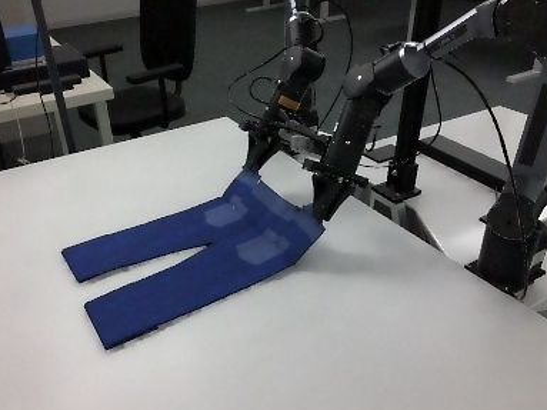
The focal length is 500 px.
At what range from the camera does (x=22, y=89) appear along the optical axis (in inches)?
66.61

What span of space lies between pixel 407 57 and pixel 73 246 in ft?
2.136

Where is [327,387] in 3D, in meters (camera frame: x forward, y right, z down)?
(0.651, 0.066, 0.233)

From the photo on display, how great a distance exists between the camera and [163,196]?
3.512 feet

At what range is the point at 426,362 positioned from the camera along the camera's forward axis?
0.692m

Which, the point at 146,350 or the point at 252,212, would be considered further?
the point at 252,212

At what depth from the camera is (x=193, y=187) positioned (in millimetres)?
1103

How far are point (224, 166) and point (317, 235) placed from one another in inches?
16.41

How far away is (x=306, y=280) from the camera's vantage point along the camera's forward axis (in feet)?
2.730

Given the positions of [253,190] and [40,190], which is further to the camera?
[40,190]

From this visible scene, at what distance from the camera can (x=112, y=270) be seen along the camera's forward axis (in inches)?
32.98

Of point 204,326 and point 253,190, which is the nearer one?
point 204,326

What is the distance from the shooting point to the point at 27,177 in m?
1.150

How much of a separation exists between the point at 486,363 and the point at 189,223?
54.8 centimetres

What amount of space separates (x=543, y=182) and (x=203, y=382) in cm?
53.9

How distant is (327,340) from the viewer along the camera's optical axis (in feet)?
2.362

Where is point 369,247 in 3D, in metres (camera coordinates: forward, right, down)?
(0.912, 0.165, 0.076)
